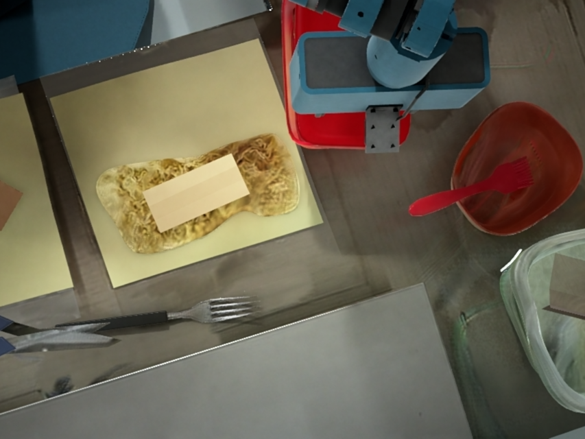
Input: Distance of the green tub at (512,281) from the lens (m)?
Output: 1.21 m
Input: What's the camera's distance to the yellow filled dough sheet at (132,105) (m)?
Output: 1.36 m
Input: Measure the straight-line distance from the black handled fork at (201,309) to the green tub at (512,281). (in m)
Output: 0.33 m
